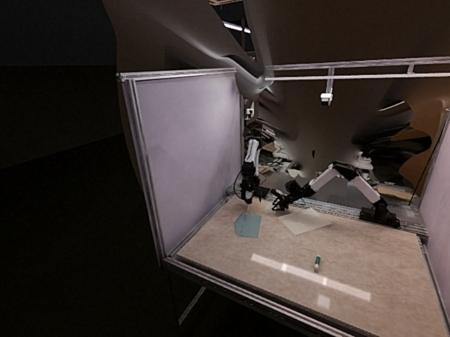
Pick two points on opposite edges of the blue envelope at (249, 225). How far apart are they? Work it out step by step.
True size ≈ 15.1 cm
Endpoints: (234, 223), (260, 227)
Size in the image = √((260 − 234)² + (227 − 223)²) = 26 px
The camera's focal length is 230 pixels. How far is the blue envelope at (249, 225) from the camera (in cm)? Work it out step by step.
Depth = focal length × true size / size in the image = 230 × 15.1 / 26 = 133.6 cm
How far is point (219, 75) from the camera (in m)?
1.47
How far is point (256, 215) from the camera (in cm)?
148.6
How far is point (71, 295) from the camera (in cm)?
187.7
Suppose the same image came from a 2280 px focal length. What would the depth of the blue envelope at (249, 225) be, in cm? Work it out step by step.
Depth = focal length × true size / size in the image = 2280 × 15.1 / 26 = 1324.2 cm
